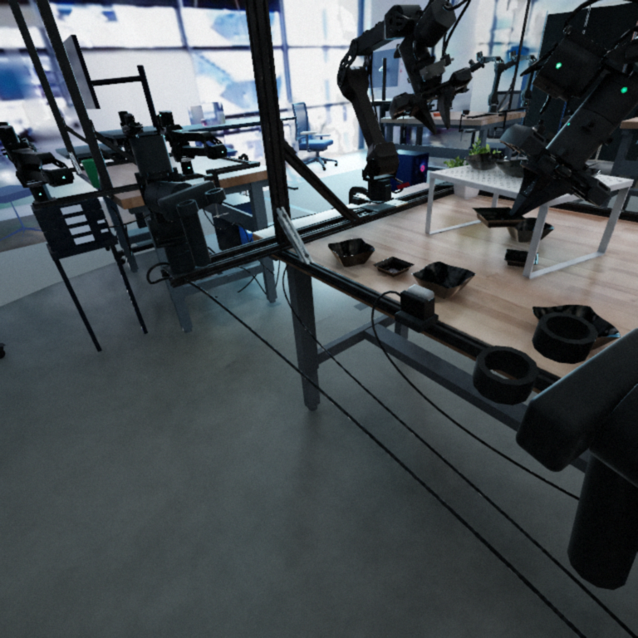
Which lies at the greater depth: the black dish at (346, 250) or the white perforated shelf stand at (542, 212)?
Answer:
black dish
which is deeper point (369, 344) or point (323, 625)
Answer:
point (369, 344)
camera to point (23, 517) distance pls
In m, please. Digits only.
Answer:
1.184
